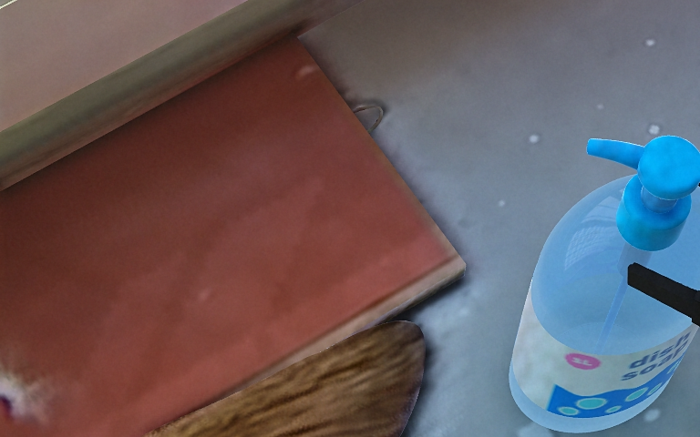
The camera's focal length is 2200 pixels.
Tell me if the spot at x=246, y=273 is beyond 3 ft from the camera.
yes
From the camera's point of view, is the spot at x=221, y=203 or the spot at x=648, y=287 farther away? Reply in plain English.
the spot at x=221, y=203
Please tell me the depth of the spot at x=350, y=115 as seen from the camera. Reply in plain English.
Estimated at 4.5 ft.
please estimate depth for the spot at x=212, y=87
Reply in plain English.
It's roughly 4.6 ft from the lens.
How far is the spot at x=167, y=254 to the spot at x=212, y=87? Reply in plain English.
It's about 0.4 ft.
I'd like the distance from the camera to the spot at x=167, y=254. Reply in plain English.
4.4 ft, roughly.
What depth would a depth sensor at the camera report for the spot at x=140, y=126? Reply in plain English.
It's about 4.5 ft away.
